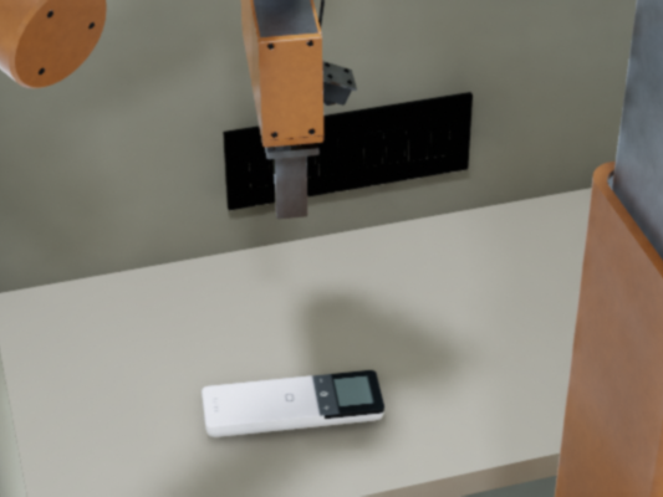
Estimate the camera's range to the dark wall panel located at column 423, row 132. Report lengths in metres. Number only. 1.68
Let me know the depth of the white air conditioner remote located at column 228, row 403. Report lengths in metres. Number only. 1.50
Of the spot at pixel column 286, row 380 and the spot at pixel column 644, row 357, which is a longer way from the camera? spot at pixel column 286, row 380
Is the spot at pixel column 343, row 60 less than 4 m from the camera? yes
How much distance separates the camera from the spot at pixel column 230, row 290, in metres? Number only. 1.66
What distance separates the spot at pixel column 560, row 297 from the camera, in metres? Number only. 1.65
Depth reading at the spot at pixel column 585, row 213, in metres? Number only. 1.76
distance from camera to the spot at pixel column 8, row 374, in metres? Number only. 1.56
